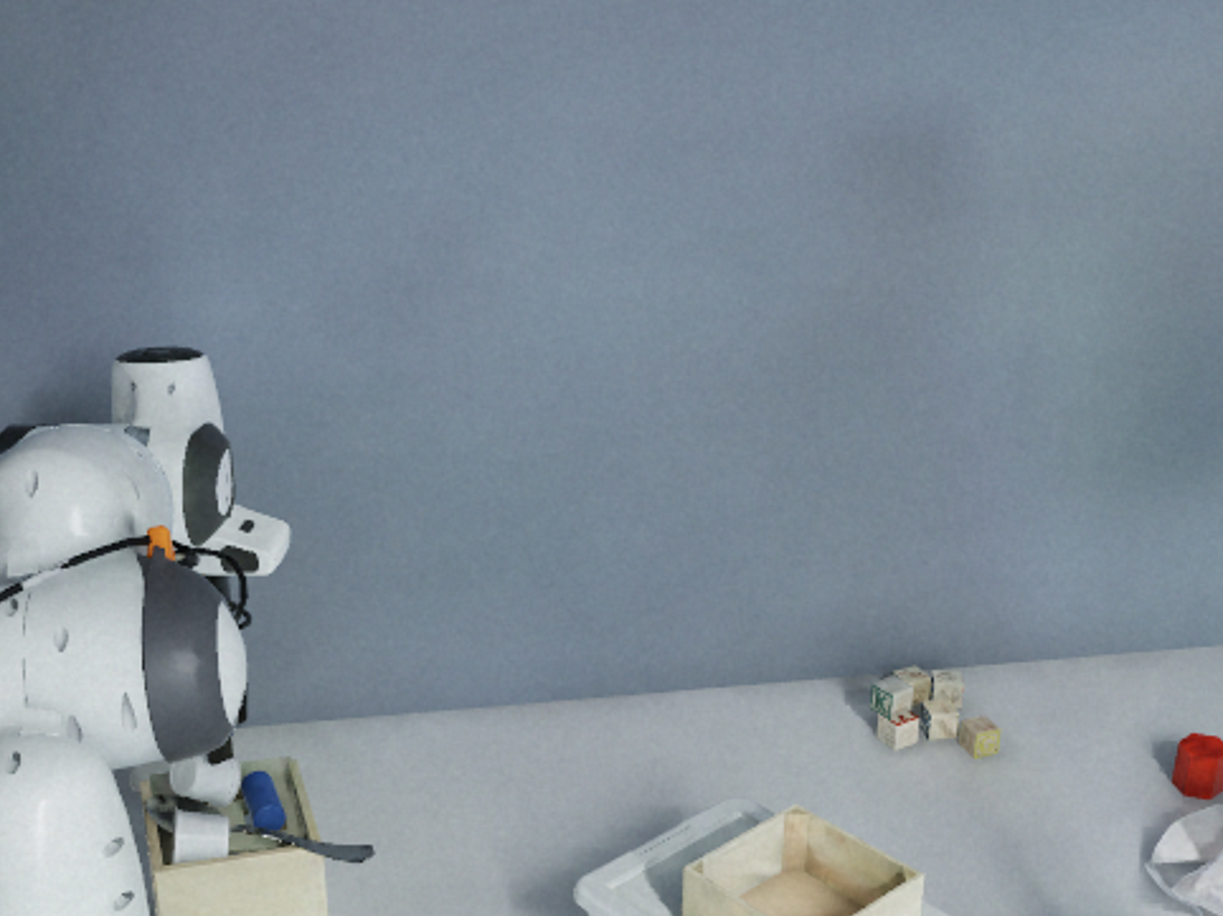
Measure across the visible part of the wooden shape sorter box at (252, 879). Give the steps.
Actual size ≈ 14.3 cm
Opposite edges: (152, 892), (324, 870)
Size in pixels = √((324 − 152)² + (892 − 870)²) = 173 px
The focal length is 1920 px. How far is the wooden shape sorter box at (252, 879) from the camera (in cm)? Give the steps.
Distance = focal length × actual size / size in pixels = 1920 × 14.3 / 173 = 158.7 cm
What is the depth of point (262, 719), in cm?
203.2
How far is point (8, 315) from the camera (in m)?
1.785
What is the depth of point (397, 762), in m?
1.968
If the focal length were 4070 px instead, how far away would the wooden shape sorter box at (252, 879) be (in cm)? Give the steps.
Distance = focal length × actual size / size in pixels = 4070 × 14.3 / 173 = 336.4 cm
